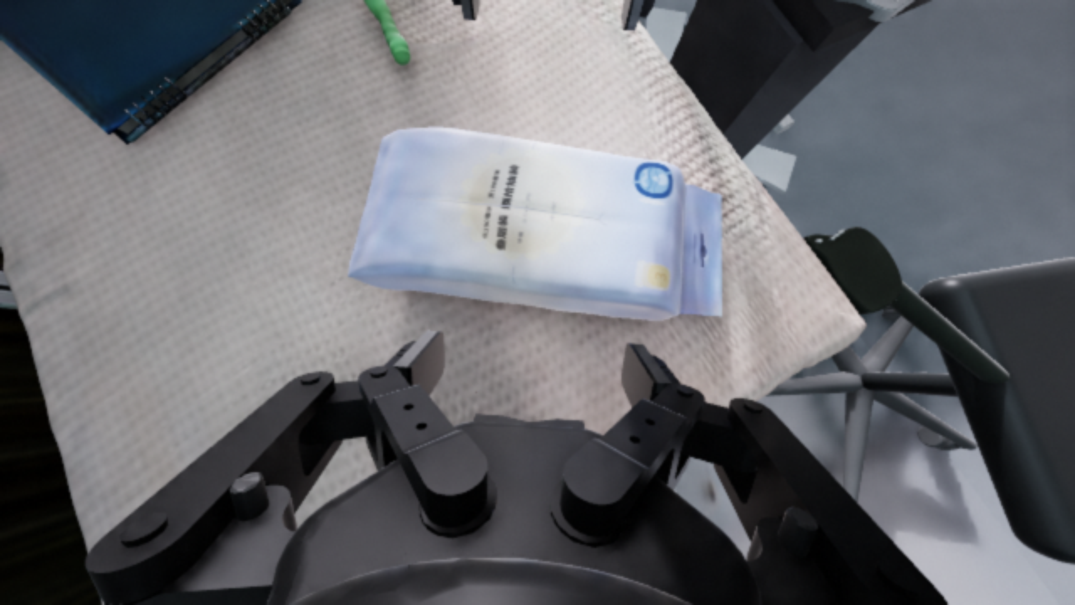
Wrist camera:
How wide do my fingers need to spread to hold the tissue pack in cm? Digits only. 11.1
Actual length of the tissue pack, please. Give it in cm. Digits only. 26.6
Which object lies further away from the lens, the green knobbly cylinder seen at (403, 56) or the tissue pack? green knobbly cylinder
